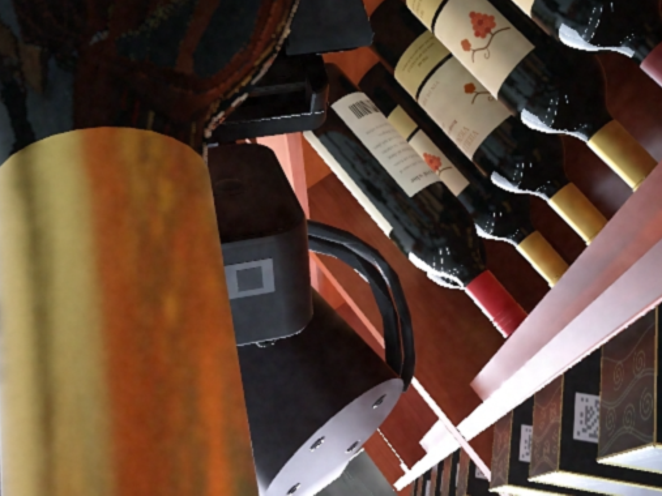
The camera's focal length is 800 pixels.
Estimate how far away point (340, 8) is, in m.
0.177
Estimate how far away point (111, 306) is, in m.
0.078
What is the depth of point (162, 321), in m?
0.078
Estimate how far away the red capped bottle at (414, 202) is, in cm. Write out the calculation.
Actual span ≈ 7.0 cm
Edges: (382, 230), (441, 179)
Apparent span = sqrt((441 - 382)^2 + (230 - 179)^2) = 78 px
Depth = focal length * actual span / apparent span = 800 * 7.0 / 78 = 71.8 cm
